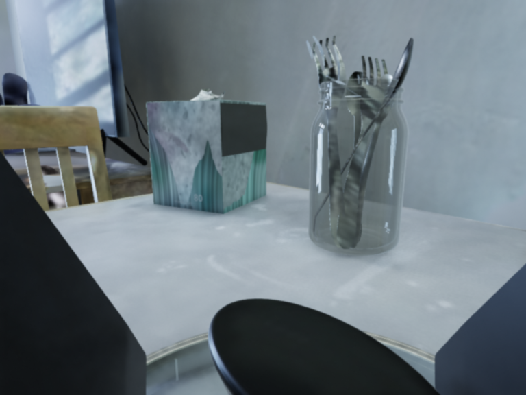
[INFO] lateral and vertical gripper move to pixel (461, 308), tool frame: 111 millimetres to the right / 15 millimetres down.
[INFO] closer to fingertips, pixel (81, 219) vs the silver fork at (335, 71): The silver fork at (335, 71).
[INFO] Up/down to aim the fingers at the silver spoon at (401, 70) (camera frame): Up.
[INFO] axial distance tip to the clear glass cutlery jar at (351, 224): 183 millimetres.
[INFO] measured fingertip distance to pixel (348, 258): 201 millimetres.
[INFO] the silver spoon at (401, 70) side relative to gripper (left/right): Right.
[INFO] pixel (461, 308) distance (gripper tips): 162 millimetres.
